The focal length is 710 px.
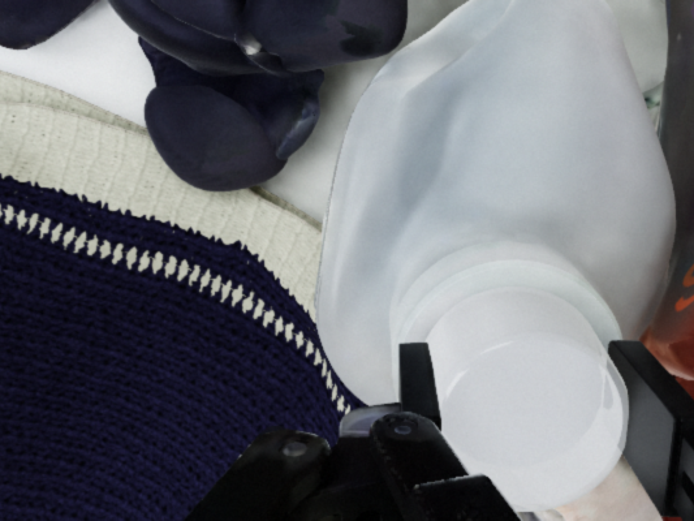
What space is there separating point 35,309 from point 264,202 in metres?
0.155

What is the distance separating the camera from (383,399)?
0.255 metres

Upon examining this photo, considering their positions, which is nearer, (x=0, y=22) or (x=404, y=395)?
(x=404, y=395)

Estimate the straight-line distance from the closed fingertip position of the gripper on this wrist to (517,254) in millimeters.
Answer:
30

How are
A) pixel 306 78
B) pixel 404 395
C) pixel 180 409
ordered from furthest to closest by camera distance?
1. pixel 180 409
2. pixel 306 78
3. pixel 404 395

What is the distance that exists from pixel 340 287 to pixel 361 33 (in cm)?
15.2

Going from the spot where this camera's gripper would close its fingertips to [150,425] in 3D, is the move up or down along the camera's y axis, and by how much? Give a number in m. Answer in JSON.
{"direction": "down", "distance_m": 0.082}

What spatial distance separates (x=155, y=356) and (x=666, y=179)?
1.132 feet

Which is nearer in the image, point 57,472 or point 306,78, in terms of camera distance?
point 306,78

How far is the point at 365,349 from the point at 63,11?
294 mm

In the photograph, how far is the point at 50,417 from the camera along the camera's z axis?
47.0cm

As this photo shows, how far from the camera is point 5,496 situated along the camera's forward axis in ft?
1.523

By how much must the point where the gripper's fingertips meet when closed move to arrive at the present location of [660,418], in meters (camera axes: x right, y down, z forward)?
(0.019, 0.003, -0.035)

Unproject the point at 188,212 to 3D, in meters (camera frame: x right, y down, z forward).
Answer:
(-0.099, -0.030, 0.445)

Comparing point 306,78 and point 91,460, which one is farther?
point 91,460

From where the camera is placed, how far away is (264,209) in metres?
0.442

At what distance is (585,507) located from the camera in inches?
12.29

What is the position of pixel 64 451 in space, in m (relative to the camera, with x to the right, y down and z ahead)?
(-0.187, 0.126, 0.476)

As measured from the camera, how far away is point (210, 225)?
44.8 centimetres

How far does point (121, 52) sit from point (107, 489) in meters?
0.281

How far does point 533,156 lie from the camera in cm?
19.4

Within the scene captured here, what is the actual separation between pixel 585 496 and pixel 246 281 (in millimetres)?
240

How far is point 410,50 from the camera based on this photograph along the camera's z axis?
0.341 meters

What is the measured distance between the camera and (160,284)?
0.448m

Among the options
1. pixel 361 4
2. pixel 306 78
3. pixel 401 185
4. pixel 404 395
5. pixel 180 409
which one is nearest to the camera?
pixel 404 395

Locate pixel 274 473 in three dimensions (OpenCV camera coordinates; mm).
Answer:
(-11, 33, 111)

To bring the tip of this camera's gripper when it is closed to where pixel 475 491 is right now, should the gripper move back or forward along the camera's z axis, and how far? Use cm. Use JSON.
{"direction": "back", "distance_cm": 7.2}
